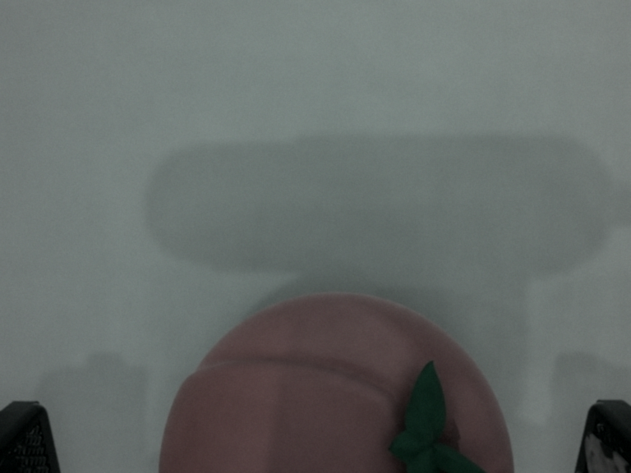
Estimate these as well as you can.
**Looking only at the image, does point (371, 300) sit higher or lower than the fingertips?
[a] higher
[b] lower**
[a] higher

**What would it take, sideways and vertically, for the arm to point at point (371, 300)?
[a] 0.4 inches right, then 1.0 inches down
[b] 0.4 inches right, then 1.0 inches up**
[b] 0.4 inches right, then 1.0 inches up

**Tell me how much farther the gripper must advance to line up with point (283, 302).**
0.3 inches

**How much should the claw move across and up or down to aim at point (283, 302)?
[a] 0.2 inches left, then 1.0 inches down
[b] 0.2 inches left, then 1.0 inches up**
[b] 0.2 inches left, then 1.0 inches up

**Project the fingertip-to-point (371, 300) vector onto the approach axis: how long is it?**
0.2 inches

